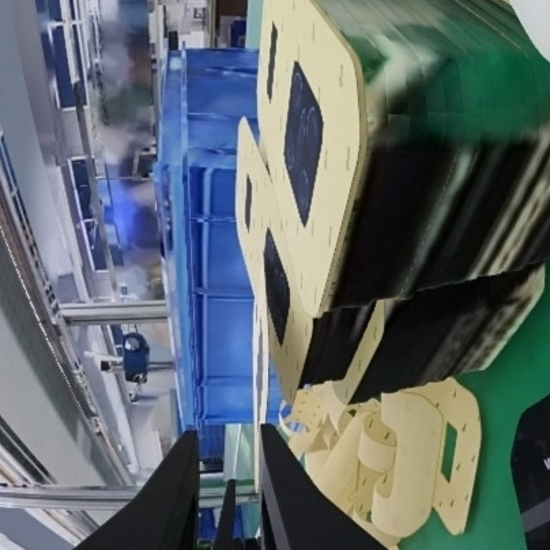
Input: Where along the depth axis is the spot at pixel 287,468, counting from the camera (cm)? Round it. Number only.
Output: 8
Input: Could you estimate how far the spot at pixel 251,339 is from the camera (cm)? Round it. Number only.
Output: 55
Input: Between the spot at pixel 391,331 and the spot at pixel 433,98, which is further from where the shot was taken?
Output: spot at pixel 391,331
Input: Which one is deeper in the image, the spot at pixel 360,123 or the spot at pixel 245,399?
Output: spot at pixel 245,399
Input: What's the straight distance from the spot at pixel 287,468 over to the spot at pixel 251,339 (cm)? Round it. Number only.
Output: 47
